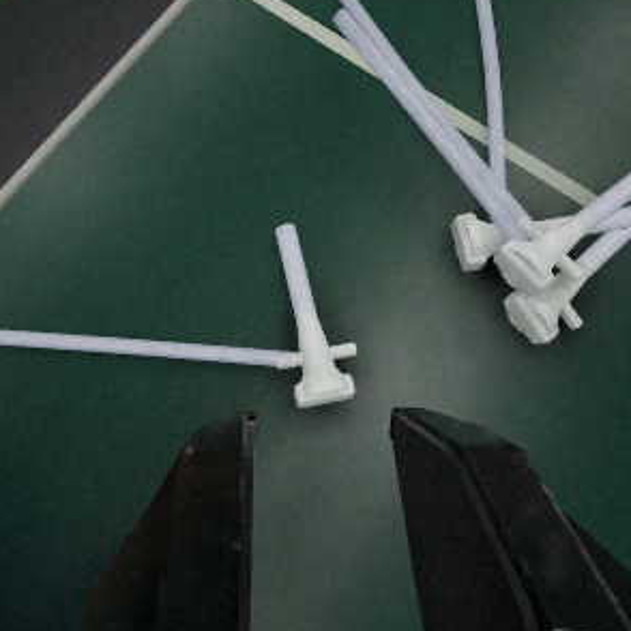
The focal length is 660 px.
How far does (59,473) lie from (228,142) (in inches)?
3.67

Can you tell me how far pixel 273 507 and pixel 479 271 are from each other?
7.7 cm

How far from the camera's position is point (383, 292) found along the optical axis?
16.6cm

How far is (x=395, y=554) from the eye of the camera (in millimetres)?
149

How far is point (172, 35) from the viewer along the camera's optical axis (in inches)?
7.07

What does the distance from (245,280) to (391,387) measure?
4.4cm

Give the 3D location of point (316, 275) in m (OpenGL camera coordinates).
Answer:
(0.000, 0.010, -0.165)

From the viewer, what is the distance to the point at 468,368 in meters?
0.16

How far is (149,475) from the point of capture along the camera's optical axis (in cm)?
14.7

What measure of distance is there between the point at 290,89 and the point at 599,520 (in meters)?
0.13

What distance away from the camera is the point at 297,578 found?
0.477 ft

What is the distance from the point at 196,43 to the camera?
0.589 feet

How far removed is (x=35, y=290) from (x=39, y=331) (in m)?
0.01

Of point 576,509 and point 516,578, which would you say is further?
point 576,509

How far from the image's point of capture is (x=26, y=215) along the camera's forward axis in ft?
0.53

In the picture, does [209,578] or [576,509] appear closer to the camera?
[209,578]

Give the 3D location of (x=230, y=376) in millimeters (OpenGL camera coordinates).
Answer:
(-21, -15, -156)

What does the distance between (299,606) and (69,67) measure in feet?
0.48

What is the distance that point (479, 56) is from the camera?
188 millimetres

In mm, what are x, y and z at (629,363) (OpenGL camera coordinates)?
(74, -12, -168)
